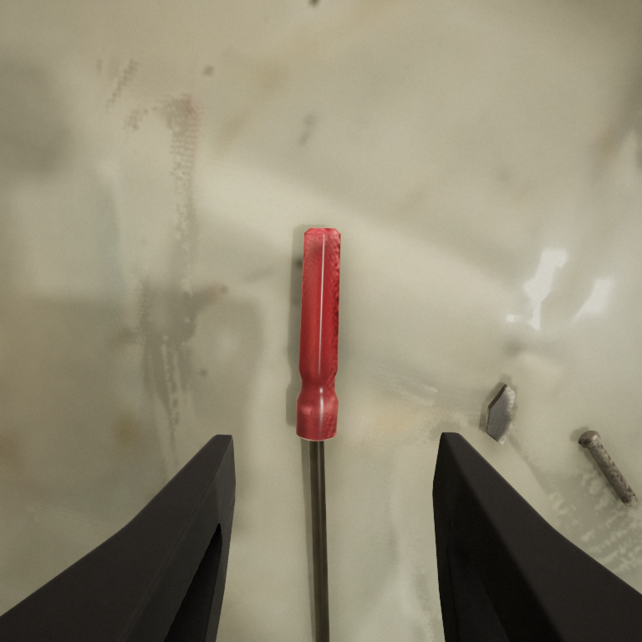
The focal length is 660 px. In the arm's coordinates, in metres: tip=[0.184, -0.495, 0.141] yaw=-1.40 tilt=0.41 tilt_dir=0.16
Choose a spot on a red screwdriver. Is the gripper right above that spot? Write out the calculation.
Red screwdriver: pixel (321, 254)
Where the gripper would land: (332, 361)
Error right in the image ~ -0.004 m
Error up in the image ~ 0.031 m
Image right, in the arm's axes = (cos(yaw), sin(yaw)) = (cos(-1.40), sin(-1.40)) = (0.170, -0.985)
Image up, in the arm's axes = (-sin(yaw), cos(yaw)) = (0.985, 0.170)
Move = error right * image right + error up * image up = -0.004 * (0.170, -0.985) + 0.031 * (0.985, 0.170) = (0.030, 0.009) m
Target = tip + move = (0.184, -0.495) + (0.030, 0.009) = (0.214, -0.486) m
Distance to move = sqrt(0.030**2 + 0.009**2) = 0.031 m
Lined up (within 0.02 m)? 0.031 >= 0.02, so no
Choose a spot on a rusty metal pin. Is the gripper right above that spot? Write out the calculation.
Rusty metal pin: pixel (614, 480)
Where the gripper would land: (332, 361)
Error right in the image ~ 0.089 m
Error up in the image ~ -0.036 m
Image right, in the arm's axes = (cos(yaw), sin(yaw)) = (cos(-1.40), sin(-1.40)) = (0.170, -0.985)
Image up, in the arm's axes = (-sin(yaw), cos(yaw)) = (0.985, 0.170)
Move = error right * image right + error up * image up = 0.089 * (0.170, -0.985) + (-0.036) * (0.985, 0.170) = (-0.020, -0.094) m
Target = tip + move = (0.184, -0.495) + (-0.020, -0.094) = (0.164, -0.589) m
Distance to move = sqrt((-0.020)**2 + (-0.094)**2) = 0.096 m
Lined up (within 0.02 m)? 0.096 >= 0.02, so no
